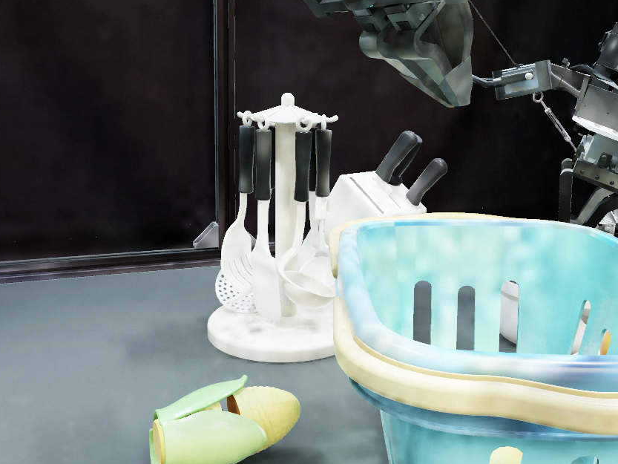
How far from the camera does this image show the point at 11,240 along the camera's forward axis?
0.745 metres

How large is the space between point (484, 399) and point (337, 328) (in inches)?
2.89

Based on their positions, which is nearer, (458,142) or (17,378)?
(17,378)

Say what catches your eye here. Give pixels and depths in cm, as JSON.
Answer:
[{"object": "toy ladle", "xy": [301, 294], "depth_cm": 54.0}, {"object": "toy slotted turner", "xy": [234, 250], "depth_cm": 58.5}, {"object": "kitchen utensil", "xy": [320, 202], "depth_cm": 55.5}, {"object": "toy kitchen knife", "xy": [386, 172], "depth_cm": 62.5}]

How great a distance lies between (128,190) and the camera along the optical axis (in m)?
0.771

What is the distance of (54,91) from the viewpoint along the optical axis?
2.373 feet

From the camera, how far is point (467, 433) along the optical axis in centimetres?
23.0

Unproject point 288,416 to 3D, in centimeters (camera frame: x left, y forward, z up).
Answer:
(1.2, 38.5, -10.7)

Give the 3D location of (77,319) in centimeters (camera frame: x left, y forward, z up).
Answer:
(21.2, 62.6, -8.1)

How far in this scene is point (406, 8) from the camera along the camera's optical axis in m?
0.369

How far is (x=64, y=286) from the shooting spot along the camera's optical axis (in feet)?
2.357

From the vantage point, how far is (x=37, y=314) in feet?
2.097

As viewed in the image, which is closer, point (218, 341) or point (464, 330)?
point (218, 341)

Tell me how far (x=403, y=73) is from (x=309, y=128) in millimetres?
119

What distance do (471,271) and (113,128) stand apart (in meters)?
0.470

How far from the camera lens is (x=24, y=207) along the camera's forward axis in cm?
74.1

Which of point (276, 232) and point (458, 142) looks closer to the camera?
point (276, 232)

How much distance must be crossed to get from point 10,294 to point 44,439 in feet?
1.010
